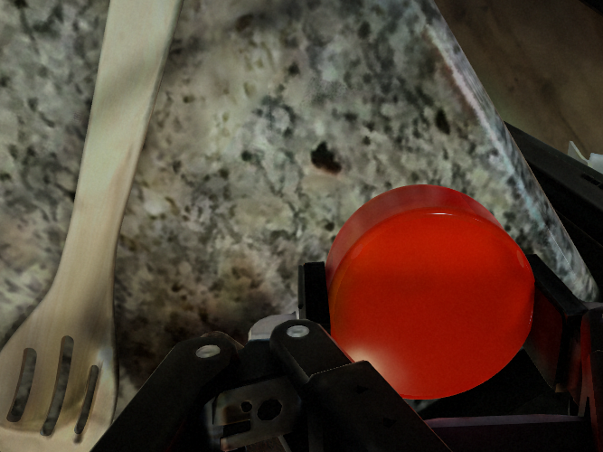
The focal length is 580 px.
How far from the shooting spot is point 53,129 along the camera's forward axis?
0.791 feet

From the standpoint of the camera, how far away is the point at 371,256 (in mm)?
142

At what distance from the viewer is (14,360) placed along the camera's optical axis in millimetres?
270

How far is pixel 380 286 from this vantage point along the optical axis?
0.144 m

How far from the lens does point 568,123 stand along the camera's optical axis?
3.590 feet

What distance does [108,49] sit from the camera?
22.2cm

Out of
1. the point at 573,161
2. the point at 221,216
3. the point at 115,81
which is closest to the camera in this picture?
the point at 115,81

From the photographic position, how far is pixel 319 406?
0.095m

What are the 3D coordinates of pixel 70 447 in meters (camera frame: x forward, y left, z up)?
(0.284, 0.112, -0.107)

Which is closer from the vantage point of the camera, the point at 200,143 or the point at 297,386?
the point at 297,386

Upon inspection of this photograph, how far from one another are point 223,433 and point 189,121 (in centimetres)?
15.3

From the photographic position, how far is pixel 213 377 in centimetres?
10.8

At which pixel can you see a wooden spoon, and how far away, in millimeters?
(128, 70), 225 millimeters

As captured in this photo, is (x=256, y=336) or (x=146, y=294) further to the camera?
(x=146, y=294)

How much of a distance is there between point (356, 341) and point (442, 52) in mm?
136

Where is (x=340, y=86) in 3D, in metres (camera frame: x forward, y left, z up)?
(0.235, -0.016, 0.056)

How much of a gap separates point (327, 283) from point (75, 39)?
149 millimetres

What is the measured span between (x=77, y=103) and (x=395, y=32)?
5.08 inches
